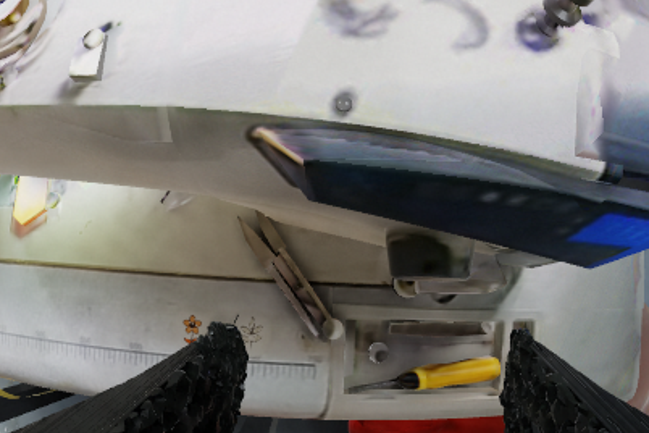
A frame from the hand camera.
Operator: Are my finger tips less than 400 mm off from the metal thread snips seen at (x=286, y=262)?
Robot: yes
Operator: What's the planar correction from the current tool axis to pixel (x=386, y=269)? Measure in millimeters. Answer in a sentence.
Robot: The gripper should go 6 mm to the right and 117 mm down.
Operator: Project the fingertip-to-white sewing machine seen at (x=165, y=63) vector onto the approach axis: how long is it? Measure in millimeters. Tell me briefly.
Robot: 65 mm along the approach axis.
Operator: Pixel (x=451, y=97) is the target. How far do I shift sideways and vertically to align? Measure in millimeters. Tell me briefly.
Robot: You'd go 24 mm to the right and 46 mm up.
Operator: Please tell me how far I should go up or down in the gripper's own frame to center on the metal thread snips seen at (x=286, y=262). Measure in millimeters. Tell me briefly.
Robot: Move 106 mm down.
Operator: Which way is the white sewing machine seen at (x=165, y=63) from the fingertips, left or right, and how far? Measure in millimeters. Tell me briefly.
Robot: Estimate: 74 mm to the left.
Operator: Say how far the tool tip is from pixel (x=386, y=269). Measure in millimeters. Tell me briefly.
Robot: 249 mm, roughly.
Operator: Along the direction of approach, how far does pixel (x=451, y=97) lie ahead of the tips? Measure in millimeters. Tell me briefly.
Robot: 75 mm forward.
